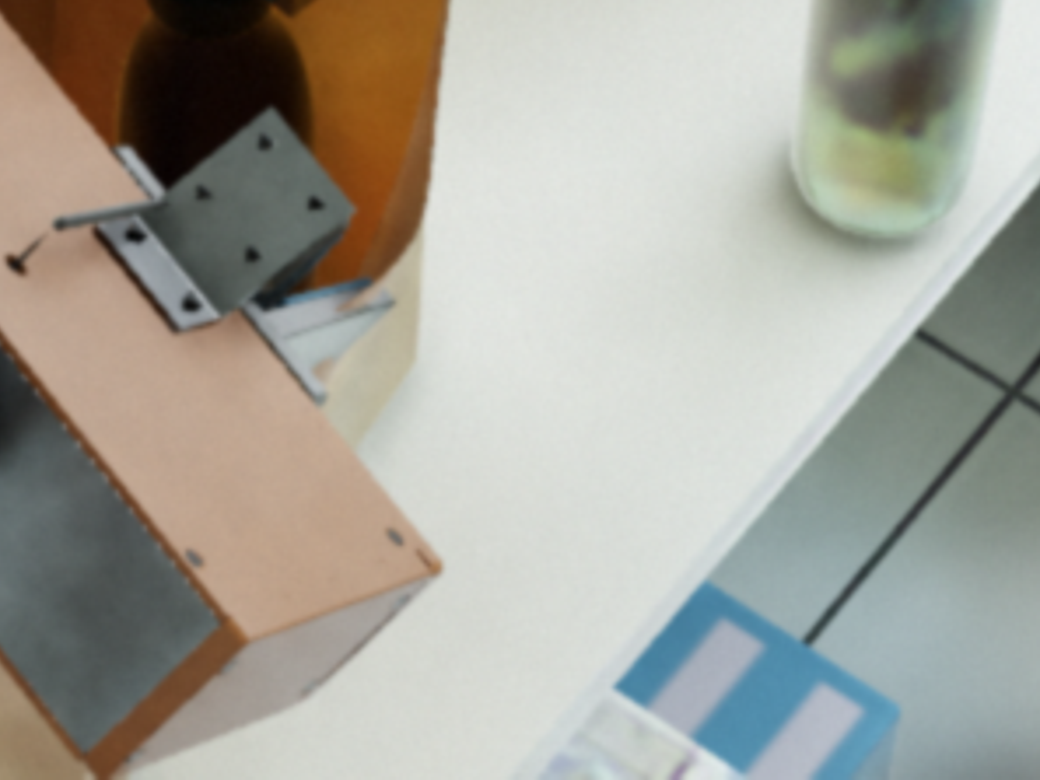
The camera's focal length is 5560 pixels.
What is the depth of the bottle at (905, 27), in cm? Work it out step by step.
True span ~ 4.9 cm
Opposite edges: (806, 16), (997, 39)
Apparent span = sqrt((997 - 806)**2 + (39 - 16)**2) = 192 px
Depth = focal length * true span / apparent span = 5560 * 4.9 / 192 = 141.9 cm
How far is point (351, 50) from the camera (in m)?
1.35
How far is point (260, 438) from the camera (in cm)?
107.9
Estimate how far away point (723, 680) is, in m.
2.20
